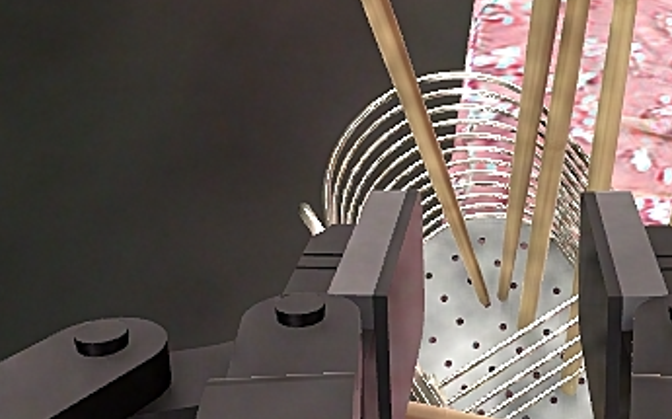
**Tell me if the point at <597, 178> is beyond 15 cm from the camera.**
Yes

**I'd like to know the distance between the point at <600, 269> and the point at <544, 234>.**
Approx. 25.9 cm

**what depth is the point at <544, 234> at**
Approx. 38.0 cm

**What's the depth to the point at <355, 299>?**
Approx. 12.2 cm

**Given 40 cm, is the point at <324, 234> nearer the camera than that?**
Yes

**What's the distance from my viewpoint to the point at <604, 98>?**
Approx. 28.7 cm

